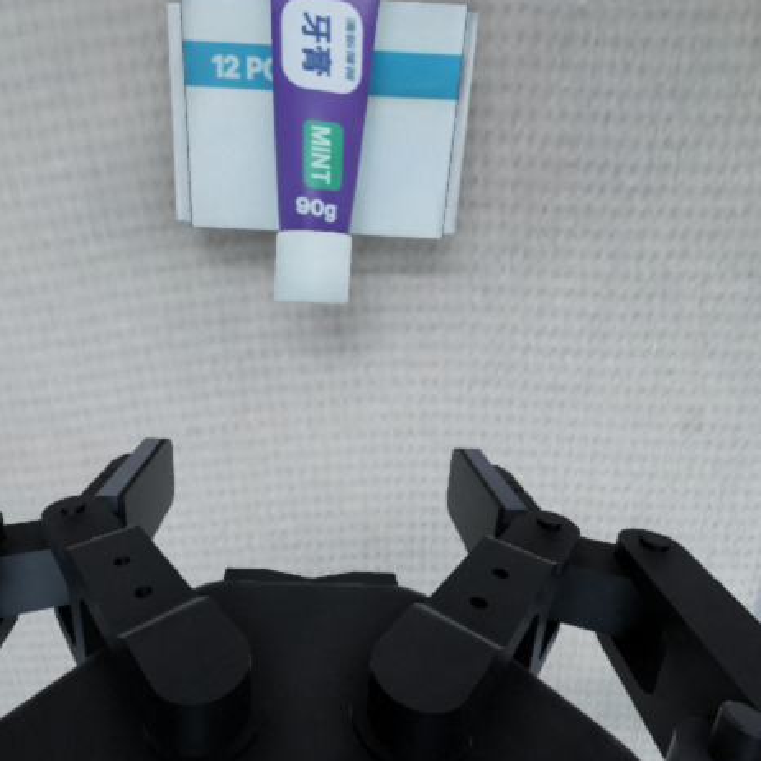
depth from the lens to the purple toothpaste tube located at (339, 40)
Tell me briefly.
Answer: Roughly 19.5 cm.
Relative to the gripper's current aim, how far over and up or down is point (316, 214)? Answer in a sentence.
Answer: You'd go 0.2 cm to the right and 7.9 cm up.
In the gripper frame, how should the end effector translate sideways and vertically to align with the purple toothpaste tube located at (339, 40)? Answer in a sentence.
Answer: In the gripper's frame, pointing the fingers straight at the purple toothpaste tube located at (339, 40) calls for a shift of 1.1 cm to the right and 14.6 cm up.
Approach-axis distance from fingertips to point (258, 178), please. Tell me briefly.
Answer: Approx. 10.4 cm.
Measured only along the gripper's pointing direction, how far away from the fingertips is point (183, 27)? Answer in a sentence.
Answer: Point (183, 27) is 10.3 cm ahead.
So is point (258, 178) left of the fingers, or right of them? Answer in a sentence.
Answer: I'd say left.
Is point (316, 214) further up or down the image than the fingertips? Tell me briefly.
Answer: Point (316, 214) is further up in the image.
